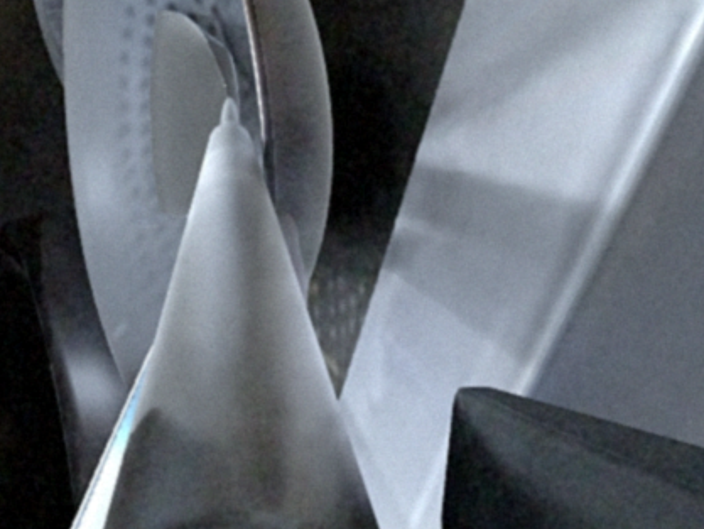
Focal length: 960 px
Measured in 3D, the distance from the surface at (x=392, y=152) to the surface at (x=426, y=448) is 5 in.
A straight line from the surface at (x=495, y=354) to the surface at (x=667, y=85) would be 4 in long.
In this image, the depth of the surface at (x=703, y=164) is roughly 9 in.
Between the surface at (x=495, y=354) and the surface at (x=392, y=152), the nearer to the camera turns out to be the surface at (x=495, y=354).
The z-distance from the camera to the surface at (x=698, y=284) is 10 in.
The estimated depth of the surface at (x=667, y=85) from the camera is 8 in.
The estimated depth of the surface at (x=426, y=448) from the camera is 12 in.
